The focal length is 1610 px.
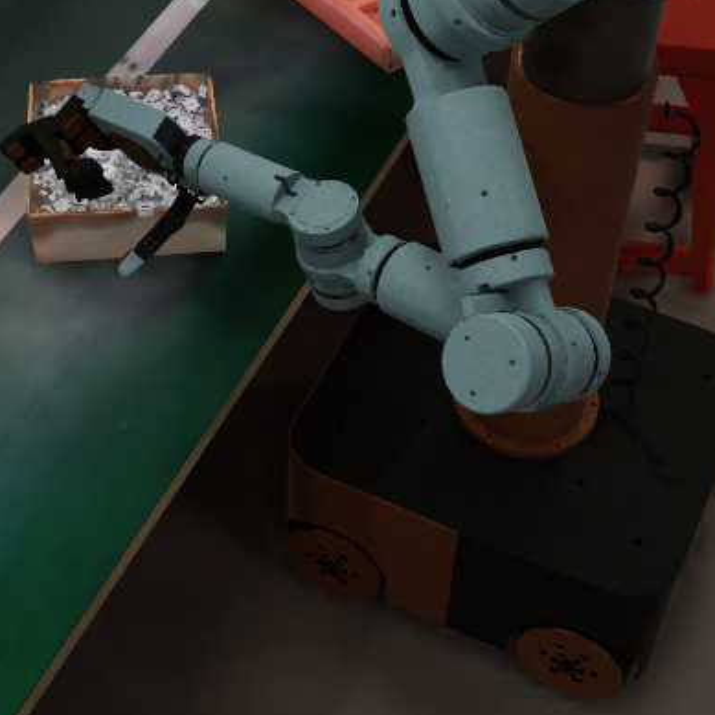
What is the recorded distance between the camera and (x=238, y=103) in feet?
6.021

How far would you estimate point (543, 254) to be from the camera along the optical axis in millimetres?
1228

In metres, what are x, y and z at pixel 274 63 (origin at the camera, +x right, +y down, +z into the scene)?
(-0.097, -0.348, 1.885)

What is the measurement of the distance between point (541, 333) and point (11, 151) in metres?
0.615

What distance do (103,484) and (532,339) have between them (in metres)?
0.487

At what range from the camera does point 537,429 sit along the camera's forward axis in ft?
6.865

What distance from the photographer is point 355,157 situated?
1782 millimetres

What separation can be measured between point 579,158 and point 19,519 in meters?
0.714

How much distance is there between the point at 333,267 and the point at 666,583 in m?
0.810

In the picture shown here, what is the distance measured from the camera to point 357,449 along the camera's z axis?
6.925 ft

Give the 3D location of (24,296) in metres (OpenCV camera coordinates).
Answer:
(-0.341, -0.062, 1.628)

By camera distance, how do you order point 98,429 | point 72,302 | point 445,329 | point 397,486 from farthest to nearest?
1. point 397,486
2. point 72,302
3. point 98,429
4. point 445,329

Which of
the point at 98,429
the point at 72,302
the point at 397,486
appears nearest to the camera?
the point at 98,429

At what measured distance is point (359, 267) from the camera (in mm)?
1359

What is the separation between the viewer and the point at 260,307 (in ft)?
5.345

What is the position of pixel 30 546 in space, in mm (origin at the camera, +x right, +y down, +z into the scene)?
(-293, 170, 1431)

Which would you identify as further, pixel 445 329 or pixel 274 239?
pixel 274 239

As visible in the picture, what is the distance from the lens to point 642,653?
2.105 metres

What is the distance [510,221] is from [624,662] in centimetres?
105.1

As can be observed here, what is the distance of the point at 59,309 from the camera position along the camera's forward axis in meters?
1.618

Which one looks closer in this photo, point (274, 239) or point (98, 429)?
point (98, 429)

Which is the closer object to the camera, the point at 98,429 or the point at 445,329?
the point at 445,329

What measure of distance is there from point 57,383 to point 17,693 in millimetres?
337
